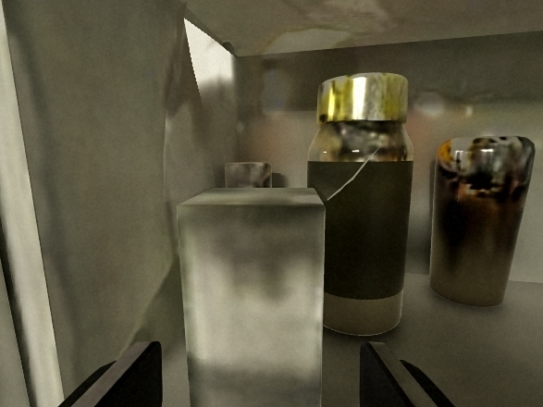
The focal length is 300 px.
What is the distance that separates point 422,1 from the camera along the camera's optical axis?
0.21 m

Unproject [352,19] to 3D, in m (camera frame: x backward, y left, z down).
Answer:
(-0.241, -0.066, -0.148)

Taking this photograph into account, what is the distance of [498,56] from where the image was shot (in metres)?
0.28

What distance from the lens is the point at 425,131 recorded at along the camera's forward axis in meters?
0.30

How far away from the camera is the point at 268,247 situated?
0.258 feet

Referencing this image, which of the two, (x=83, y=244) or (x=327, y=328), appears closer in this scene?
(x=83, y=244)

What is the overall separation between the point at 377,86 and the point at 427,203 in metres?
0.17

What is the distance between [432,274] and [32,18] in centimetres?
32.3

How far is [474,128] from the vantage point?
29.1 cm

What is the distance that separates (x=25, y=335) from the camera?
123mm

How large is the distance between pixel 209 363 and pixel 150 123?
145 mm

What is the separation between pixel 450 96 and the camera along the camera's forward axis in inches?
11.47

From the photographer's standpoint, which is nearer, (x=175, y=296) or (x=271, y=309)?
(x=271, y=309)

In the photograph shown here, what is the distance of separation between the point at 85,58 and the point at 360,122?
155mm

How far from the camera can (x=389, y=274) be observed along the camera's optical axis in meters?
0.20

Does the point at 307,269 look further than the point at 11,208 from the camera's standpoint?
No

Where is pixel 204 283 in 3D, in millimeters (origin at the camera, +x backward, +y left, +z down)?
(-81, 19, 22)
